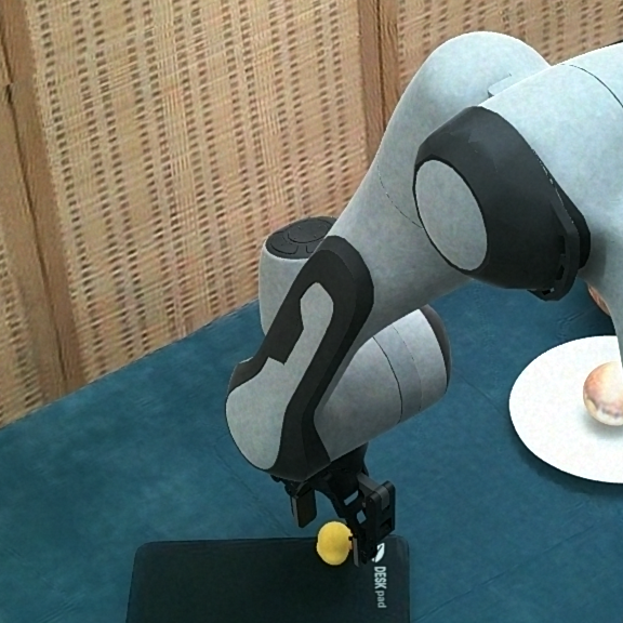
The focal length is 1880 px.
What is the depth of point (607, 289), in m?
1.061
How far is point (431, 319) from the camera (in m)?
1.441
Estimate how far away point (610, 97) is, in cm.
106.5
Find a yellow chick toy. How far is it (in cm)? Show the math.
Location: (341, 544)
Edges: (334, 521), (334, 564)
Size in the image = 564 - 521 = 43 px
Physical size ≈ 3.8 cm
Depth = focal length × physical size / size in the image = 1880 × 3.8 / 43 = 166.1 cm
